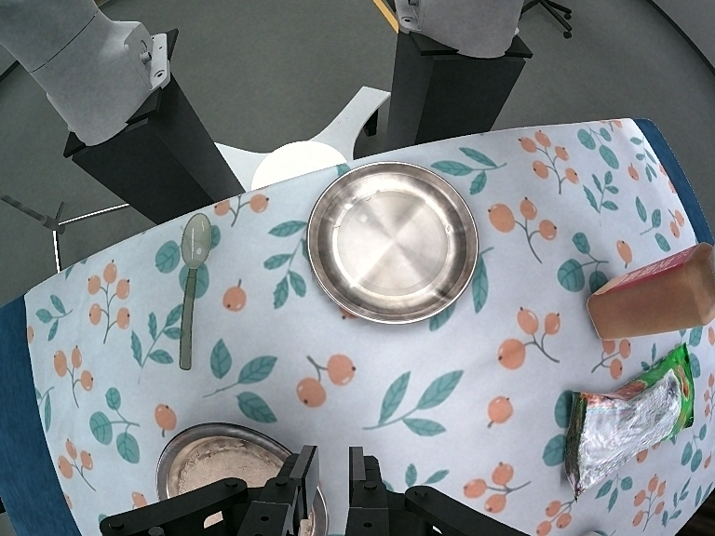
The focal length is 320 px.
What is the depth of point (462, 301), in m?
0.246
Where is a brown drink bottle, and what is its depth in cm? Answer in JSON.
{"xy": [661, 286], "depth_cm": 15.1}
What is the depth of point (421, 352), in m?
0.237
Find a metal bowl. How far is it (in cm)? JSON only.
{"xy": [168, 474], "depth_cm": 17.6}
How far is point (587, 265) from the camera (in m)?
0.253
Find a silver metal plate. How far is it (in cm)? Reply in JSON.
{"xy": [402, 268], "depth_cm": 25.2}
